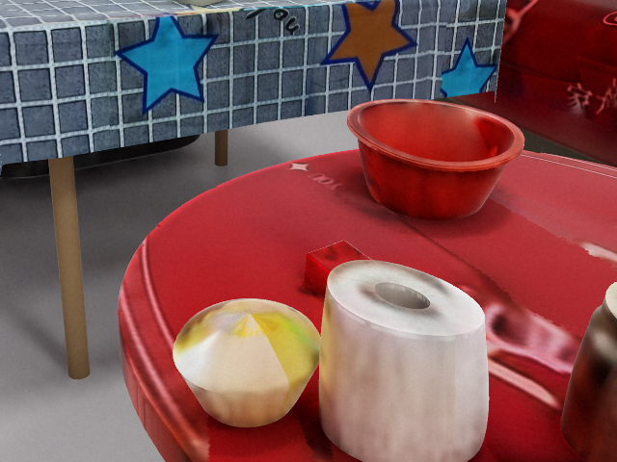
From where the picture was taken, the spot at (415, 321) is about 47.7 centimetres away.
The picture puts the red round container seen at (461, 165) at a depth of 75.8 centimetres.
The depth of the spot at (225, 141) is 198.3 centimetres.
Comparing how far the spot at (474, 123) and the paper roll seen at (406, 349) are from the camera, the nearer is the paper roll seen at (406, 349).
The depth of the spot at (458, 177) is 77.3 centimetres.
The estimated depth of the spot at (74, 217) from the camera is 113.2 centimetres.
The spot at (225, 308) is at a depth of 54.2 centimetres.
